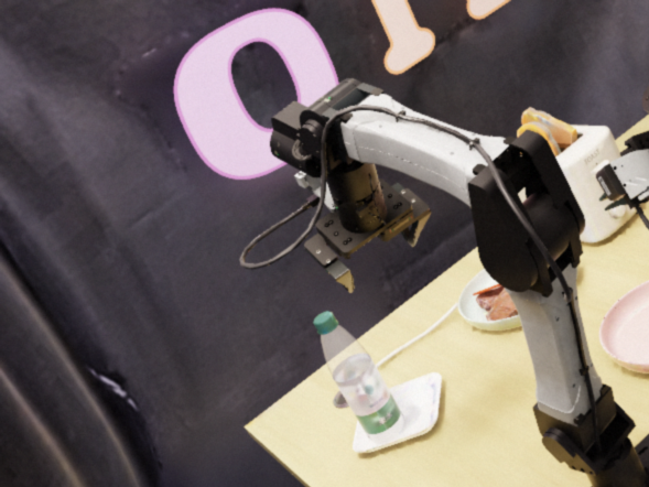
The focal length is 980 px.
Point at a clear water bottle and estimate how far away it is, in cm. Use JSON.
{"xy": [355, 381], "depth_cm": 140.0}
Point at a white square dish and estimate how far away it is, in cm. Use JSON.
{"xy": [423, 415], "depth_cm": 146.9}
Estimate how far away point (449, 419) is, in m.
1.438
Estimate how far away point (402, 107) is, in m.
0.995
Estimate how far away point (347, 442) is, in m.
1.507
